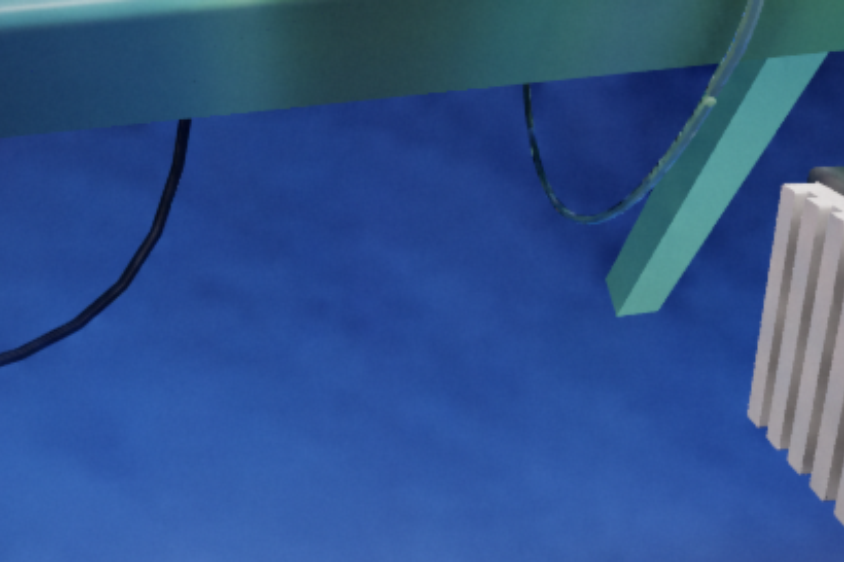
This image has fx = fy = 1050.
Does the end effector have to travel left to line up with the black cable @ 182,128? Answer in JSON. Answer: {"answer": true}
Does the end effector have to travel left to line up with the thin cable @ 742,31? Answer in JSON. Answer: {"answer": false}
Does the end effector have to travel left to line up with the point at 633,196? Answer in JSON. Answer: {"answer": false}
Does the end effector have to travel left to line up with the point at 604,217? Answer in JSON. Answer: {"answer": false}
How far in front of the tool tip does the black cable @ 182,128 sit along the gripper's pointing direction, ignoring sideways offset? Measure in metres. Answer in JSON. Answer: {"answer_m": 0.252}
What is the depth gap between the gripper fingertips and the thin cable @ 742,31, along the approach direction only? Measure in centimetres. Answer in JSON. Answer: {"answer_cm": 12.0}
